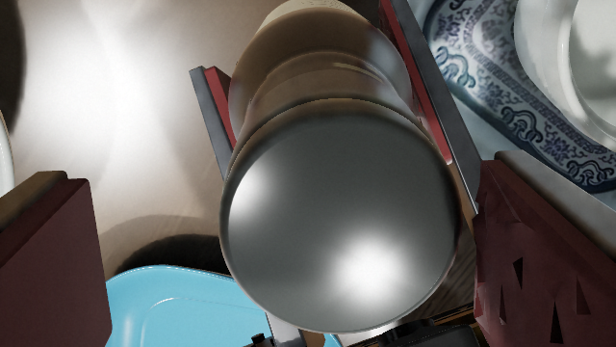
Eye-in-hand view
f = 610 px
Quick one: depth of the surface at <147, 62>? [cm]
26.0 centimetres or so.
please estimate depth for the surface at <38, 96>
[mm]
Close to 264 millimetres.
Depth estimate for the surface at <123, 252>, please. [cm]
About 28.7 centimetres from the camera.
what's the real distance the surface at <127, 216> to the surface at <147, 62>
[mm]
Around 72 millimetres, point to point.
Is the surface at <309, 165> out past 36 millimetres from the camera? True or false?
true
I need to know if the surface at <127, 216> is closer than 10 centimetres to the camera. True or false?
false
